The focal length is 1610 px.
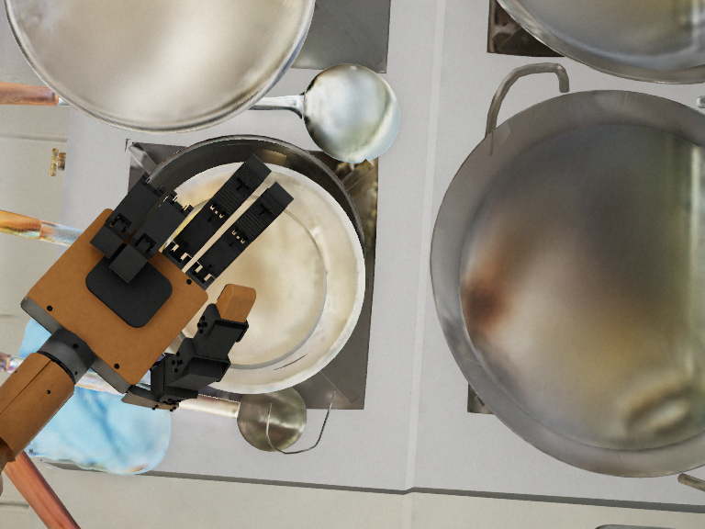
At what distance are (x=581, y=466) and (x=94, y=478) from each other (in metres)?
0.560

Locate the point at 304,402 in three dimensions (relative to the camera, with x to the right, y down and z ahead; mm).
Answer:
(-55, 156, 1824)

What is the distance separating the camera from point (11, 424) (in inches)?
53.47

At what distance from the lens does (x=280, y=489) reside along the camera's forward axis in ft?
6.034

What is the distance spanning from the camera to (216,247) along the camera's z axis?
4.917ft

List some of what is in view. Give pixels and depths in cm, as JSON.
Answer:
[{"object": "steel ladle", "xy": [352, 114], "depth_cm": 186.5}]

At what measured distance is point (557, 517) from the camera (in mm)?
1749

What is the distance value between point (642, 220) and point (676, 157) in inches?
3.15

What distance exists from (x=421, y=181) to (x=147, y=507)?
0.495 meters

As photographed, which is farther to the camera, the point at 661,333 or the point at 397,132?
the point at 397,132

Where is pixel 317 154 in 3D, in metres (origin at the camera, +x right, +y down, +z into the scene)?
(-0.042, -0.129, 1.900)

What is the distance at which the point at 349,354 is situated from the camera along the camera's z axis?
1.863m

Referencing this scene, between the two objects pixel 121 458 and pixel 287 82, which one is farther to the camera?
pixel 287 82

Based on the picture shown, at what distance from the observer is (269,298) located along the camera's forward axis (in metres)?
1.805

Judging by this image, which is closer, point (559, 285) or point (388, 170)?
point (559, 285)

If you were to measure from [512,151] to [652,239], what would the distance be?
0.574ft

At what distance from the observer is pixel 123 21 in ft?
4.863

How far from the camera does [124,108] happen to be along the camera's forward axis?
1.492 meters
